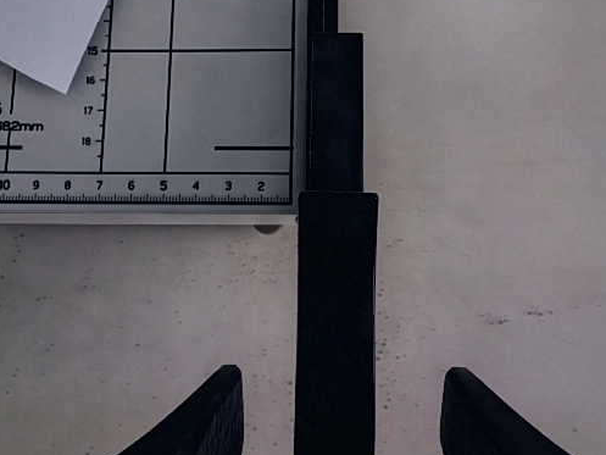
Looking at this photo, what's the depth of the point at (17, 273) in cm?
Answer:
~18.1 centimetres
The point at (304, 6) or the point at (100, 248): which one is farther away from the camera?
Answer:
the point at (100, 248)
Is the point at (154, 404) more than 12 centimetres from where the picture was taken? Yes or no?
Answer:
yes
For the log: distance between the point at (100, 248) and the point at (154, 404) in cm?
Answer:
~6.2 centimetres
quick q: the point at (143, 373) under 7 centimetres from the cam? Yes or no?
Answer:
no
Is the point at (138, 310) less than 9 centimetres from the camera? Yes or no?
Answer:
no
